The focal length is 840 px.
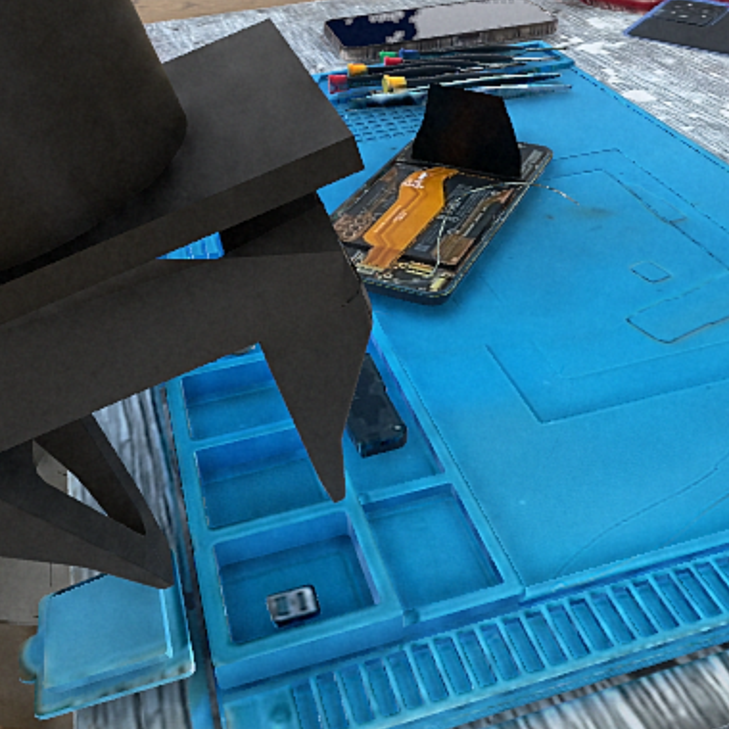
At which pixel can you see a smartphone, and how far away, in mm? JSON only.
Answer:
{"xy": [469, 16], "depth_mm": 659}

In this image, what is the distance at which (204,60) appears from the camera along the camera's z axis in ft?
0.541

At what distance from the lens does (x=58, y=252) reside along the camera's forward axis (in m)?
0.123

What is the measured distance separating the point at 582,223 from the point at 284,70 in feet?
0.928

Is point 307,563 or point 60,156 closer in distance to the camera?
point 60,156

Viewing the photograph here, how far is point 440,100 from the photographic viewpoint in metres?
0.409

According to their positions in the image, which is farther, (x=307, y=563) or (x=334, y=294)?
(x=307, y=563)

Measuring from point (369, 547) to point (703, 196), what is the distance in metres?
0.279

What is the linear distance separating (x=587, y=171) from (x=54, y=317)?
1.223ft

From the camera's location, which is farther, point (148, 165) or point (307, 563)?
point (307, 563)

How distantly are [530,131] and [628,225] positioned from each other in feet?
0.388

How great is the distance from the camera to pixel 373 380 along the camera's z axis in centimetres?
30.8

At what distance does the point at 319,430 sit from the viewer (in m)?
0.170

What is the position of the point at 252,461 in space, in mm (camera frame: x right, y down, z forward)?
(-38, 33, 285)

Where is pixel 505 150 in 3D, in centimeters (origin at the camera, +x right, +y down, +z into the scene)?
(7.0, -10.6, 41.6)

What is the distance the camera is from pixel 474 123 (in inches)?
16.19

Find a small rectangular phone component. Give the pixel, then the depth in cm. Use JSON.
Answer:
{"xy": [302, 599], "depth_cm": 23.8}

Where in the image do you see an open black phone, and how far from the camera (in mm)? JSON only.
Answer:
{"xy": [428, 231], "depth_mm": 385}

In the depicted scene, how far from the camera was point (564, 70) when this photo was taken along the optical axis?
57.0 centimetres

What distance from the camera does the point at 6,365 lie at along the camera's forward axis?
13.0cm
